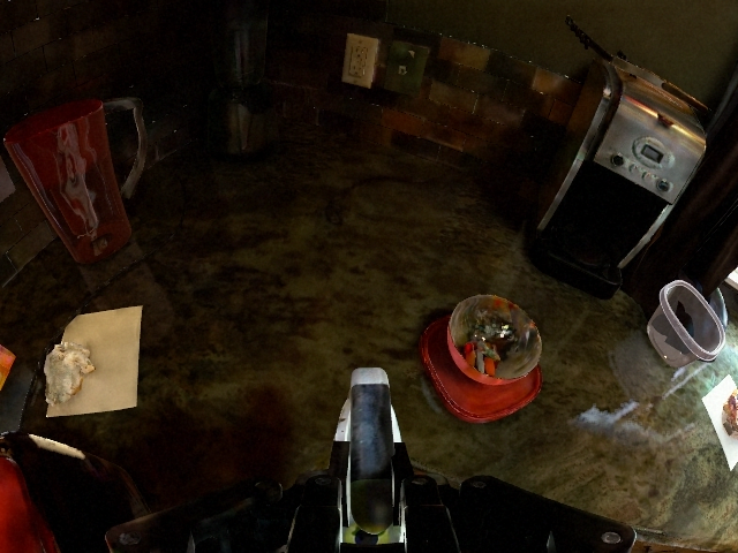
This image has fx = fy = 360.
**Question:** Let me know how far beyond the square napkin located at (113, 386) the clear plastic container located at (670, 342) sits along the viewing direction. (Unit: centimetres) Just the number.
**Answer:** 10.1

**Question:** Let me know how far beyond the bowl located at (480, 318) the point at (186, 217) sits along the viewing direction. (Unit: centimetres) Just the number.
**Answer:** 10.9

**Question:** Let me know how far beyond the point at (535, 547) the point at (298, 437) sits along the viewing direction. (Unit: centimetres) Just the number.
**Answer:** 28.4

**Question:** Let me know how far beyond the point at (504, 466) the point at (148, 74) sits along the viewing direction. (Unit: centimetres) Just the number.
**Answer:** 18.7

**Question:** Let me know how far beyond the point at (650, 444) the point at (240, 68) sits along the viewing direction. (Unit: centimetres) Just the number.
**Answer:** 20.4

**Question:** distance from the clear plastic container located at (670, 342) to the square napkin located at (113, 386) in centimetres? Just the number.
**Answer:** 82.8

